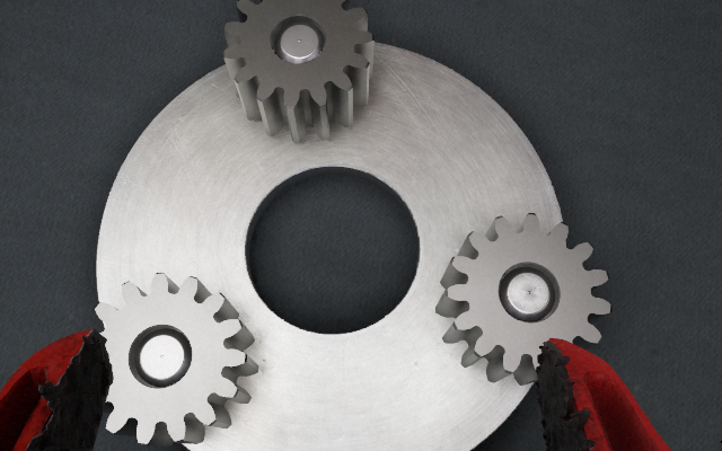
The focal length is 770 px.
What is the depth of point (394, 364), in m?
0.22
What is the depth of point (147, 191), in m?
0.23
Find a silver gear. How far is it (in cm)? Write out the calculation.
Pixel: (507, 339)
Endpoints: (443, 341), (589, 256)
Size in pixels = √((589 - 443)² + (341 - 256)²) = 169 px
Real size ≈ 4.5 cm
Distance = focal length × real size / size in pixels = 770 × 4.5 / 169 = 20.5 cm
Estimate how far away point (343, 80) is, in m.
0.21
